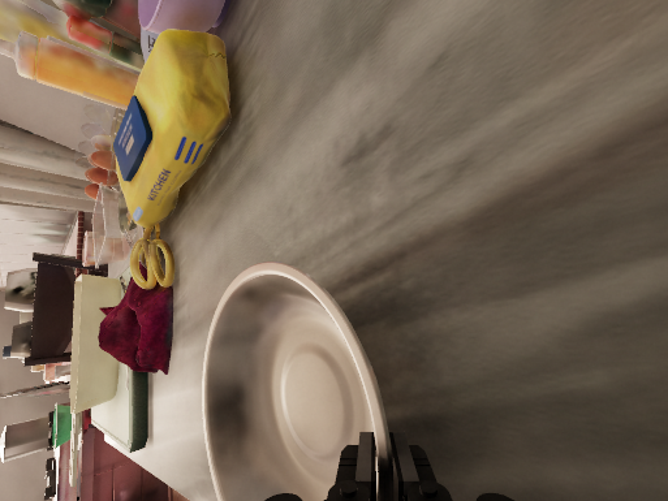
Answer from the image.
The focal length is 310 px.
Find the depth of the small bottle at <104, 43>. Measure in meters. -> Around 0.486 m.
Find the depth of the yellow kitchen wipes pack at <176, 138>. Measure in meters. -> Around 0.348 m.
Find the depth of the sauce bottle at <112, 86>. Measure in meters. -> Around 0.502 m.
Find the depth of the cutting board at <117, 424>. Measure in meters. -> Around 0.561 m.
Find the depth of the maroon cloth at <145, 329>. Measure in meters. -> Around 0.450 m.
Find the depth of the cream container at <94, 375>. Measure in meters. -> Around 0.550 m.
